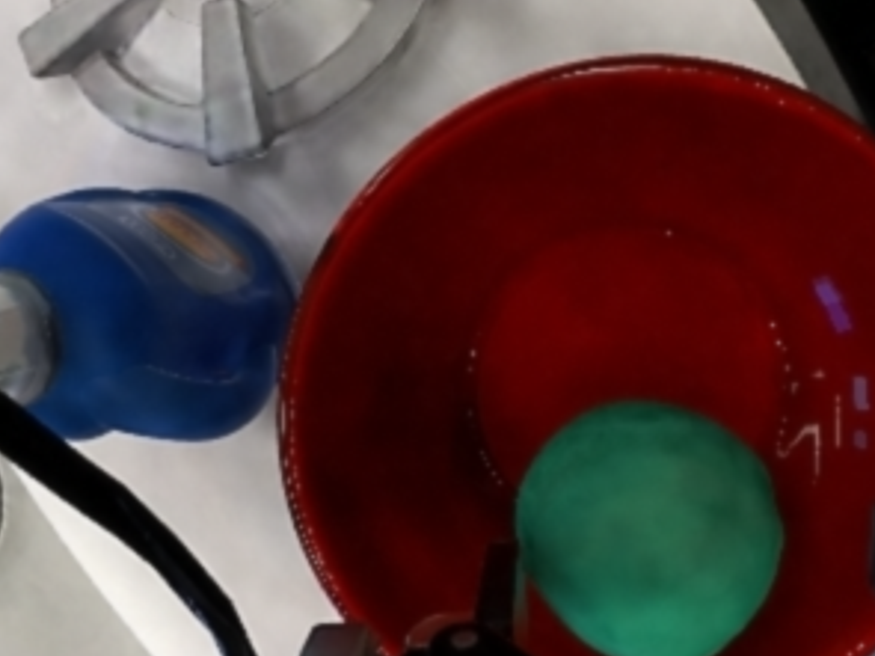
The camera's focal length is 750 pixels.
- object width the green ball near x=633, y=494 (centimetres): 6.2
